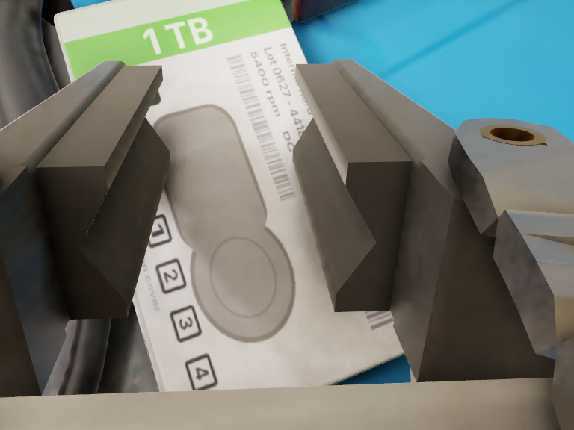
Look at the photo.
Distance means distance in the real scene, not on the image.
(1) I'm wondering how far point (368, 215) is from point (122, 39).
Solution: 9.3 centimetres
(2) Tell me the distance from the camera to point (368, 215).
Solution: 6.2 centimetres
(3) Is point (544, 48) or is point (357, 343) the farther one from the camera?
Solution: point (544, 48)
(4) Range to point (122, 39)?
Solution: 12.6 centimetres
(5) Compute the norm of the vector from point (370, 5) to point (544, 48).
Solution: 5.0 centimetres
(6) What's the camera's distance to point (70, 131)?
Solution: 6.6 centimetres
